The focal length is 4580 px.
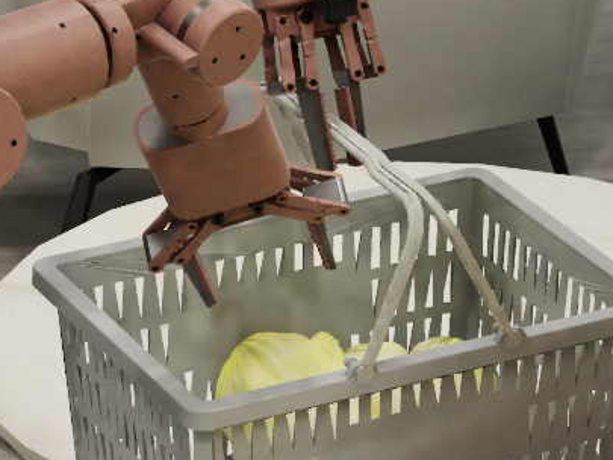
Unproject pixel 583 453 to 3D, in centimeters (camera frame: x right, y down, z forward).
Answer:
(20.6, 16.6, 340.1)

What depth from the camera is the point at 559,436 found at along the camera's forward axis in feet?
10.874

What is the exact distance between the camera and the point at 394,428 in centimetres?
323.7

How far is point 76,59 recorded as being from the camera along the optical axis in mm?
2835

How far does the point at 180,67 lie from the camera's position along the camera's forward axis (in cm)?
298.6

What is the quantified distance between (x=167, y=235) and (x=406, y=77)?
2.037 meters

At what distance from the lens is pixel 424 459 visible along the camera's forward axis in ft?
10.708

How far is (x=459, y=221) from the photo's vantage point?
11.489 ft

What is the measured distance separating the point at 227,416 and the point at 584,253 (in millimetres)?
359

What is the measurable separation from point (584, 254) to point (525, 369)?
133 millimetres

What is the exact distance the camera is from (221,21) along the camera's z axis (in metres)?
2.881

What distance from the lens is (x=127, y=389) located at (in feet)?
10.716

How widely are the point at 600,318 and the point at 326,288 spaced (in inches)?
10.91

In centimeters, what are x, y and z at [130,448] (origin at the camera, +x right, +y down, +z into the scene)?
(-13.1, 16.4, 342.7)

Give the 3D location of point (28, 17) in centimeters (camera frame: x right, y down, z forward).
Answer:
(-17.2, -13.2, 283.5)

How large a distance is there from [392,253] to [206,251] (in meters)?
0.880

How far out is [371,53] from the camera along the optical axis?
3277 mm
